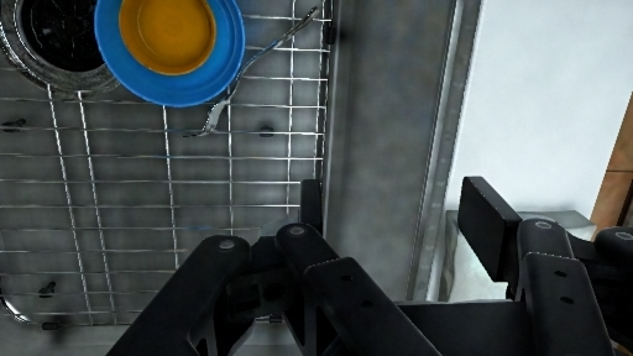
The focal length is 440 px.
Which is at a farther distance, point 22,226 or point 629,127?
point 629,127

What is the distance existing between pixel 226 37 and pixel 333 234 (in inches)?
9.24

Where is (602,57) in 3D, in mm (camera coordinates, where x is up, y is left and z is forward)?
(59, -139, 214)

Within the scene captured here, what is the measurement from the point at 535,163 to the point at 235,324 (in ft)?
0.610

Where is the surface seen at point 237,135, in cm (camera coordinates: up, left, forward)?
(4.4, 8.2, 45.6)

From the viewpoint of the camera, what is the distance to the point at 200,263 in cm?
10.5

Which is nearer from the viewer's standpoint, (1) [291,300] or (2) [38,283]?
(1) [291,300]

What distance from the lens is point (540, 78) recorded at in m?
0.214

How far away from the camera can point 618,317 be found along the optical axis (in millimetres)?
117

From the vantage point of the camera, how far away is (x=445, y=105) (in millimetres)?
237

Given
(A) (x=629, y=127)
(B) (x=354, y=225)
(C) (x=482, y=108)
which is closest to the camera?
(C) (x=482, y=108)

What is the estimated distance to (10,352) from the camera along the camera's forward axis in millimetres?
479

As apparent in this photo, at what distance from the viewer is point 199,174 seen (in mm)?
470

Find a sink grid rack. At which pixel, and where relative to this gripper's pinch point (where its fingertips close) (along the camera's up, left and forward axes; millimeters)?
[56,325], offset (-161, 324, 331)

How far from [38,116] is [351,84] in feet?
1.012

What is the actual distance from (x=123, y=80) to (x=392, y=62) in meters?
0.223

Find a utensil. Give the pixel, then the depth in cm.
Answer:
(214, 114), 41.9 cm

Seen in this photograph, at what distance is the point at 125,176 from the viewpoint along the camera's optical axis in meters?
0.464

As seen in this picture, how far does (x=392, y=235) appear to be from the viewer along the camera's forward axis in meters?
0.306
